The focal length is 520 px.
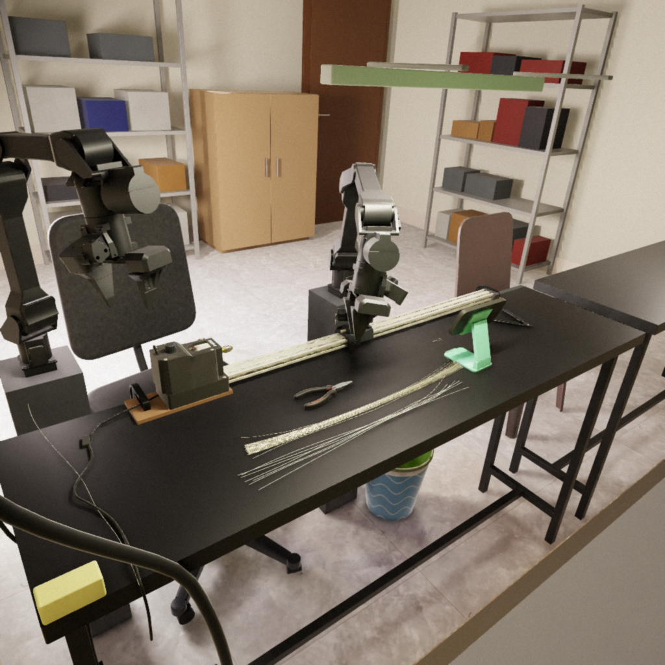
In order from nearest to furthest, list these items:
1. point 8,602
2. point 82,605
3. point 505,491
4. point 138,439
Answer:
point 82,605 → point 138,439 → point 8,602 → point 505,491

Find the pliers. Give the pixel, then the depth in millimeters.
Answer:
(325, 398), 1004 millimeters

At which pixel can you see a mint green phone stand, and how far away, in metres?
(481,361), 1.143 metres

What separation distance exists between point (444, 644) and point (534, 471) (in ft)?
3.136

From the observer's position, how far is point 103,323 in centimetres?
158.1

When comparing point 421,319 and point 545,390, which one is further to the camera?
point 421,319

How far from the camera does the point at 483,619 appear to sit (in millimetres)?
1382

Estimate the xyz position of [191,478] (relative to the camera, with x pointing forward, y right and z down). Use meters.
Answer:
(0.809, -0.222, 0.229)

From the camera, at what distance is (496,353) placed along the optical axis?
48.17 inches

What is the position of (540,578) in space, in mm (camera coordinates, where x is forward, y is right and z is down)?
(1559, 630, 746)

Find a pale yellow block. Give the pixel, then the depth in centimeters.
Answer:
[88,586], 60.2 centimeters

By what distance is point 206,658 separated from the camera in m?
1.341

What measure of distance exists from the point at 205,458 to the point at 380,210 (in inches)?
21.33

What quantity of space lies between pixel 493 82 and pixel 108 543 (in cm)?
85.2

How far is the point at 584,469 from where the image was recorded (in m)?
2.068

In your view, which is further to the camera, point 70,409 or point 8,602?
point 8,602

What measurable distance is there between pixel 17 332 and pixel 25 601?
93.3 centimetres

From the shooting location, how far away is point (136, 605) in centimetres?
146.1

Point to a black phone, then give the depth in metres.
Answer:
(467, 313), 1.088 metres

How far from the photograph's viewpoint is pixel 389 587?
1.551m

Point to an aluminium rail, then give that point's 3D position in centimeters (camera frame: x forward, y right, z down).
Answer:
(250, 365), at (106.6, -16.9, 6.9)

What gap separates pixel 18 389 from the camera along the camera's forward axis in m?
1.004
